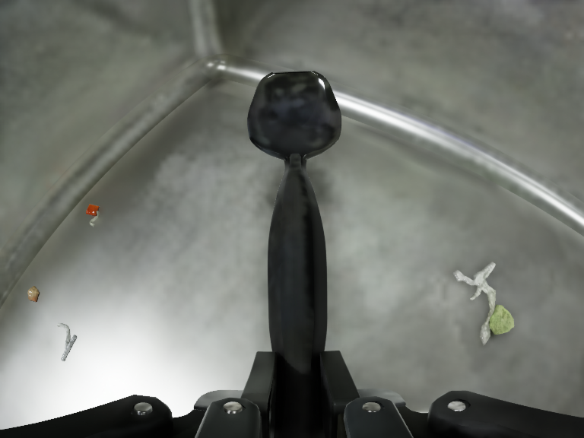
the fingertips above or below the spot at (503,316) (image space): below
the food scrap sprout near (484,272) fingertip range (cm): 14.4
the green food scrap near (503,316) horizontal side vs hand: right
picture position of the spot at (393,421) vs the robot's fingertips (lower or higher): lower
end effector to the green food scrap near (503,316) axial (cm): 5.1
